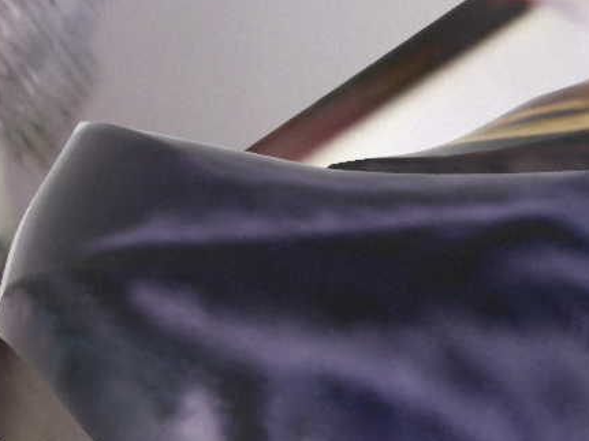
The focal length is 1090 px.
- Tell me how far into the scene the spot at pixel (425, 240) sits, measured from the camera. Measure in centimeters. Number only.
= 18.1
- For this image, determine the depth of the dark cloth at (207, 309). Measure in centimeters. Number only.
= 16.2
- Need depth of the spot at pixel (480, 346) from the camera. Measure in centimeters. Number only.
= 16.4
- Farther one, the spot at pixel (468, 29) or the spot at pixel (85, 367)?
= spot at pixel (468, 29)
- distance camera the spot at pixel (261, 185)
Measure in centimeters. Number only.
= 19.0
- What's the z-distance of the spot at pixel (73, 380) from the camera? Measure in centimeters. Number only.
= 15.8
